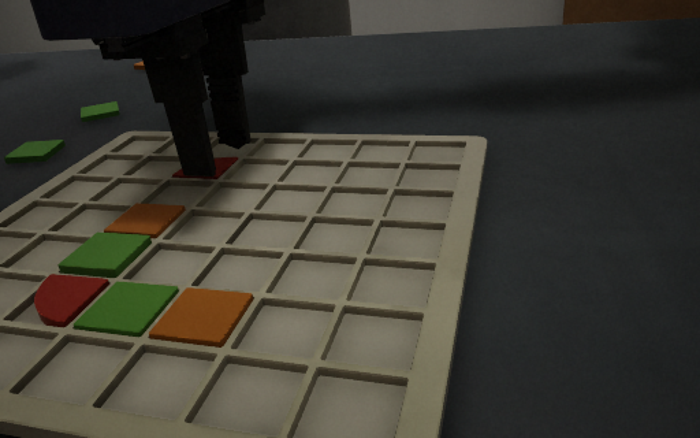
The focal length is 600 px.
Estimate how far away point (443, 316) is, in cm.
19.3
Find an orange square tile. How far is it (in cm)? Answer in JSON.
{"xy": [162, 215], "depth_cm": 27.1}
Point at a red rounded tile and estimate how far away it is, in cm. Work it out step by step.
Location: (73, 294)
Opposite edges: (39, 318), (83, 276)
Size in the image = sqrt((83 - 39)**2 + (318 - 276)**2) = 61 px
Physical size ~ 2.3 cm
Depth = focal length * physical size / size in the image = 600 * 2.3 / 61 = 22.6 cm
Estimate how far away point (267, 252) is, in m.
0.239
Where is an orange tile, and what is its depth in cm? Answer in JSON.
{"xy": [196, 319], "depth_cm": 20.0}
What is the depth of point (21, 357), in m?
0.199
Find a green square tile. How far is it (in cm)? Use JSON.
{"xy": [45, 152], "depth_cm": 37.0}
